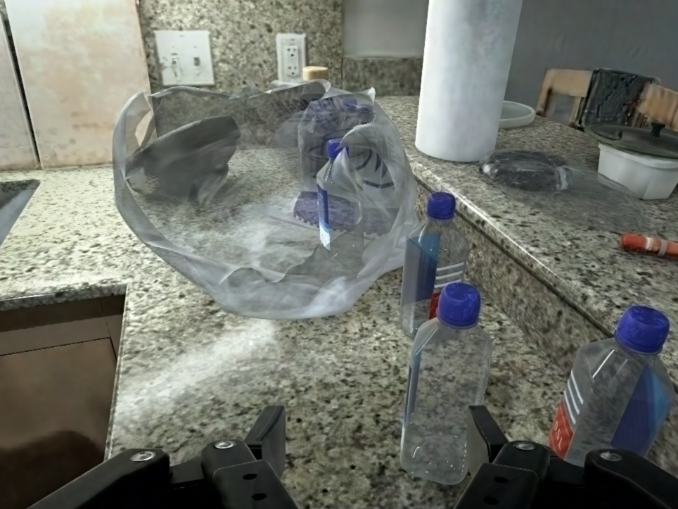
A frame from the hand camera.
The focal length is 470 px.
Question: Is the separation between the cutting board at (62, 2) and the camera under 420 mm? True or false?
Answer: false

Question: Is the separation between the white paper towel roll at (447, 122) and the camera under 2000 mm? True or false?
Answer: true

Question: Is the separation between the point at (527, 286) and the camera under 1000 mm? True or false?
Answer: true

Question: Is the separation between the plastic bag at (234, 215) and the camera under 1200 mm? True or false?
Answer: true

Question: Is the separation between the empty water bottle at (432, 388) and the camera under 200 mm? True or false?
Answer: false

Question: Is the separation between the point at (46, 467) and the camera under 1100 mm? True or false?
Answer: true

